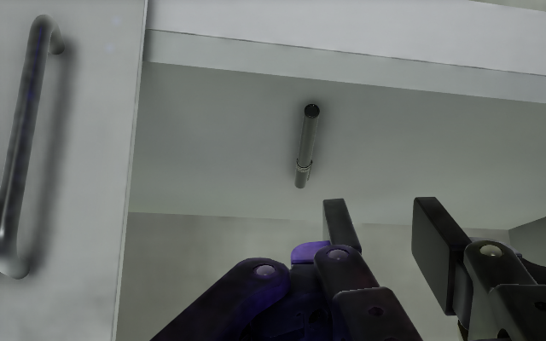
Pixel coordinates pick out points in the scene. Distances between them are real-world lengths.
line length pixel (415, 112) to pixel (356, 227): 29 centimetres.
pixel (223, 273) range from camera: 53 centimetres.
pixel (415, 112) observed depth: 31 centimetres.
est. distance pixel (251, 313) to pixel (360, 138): 26 centimetres.
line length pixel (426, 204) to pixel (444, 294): 3 centimetres.
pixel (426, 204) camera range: 16 centimetres.
